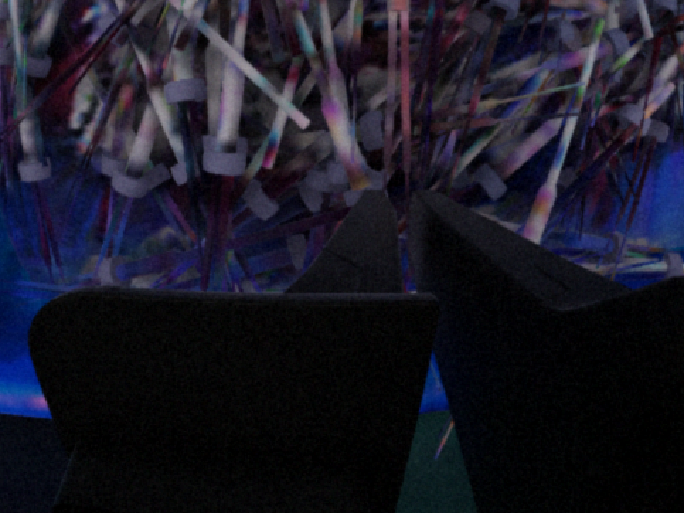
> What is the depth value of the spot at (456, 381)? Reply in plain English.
Roughly 0.087 m from the viewpoint.
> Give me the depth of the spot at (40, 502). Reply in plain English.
Approximately 0.171 m.
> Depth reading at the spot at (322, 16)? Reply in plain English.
The spot at (322, 16) sits about 0.116 m away.
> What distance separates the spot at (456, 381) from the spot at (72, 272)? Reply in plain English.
I'd say 0.127 m.
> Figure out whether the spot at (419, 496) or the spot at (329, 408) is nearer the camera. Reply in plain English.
Closer: the spot at (329, 408)
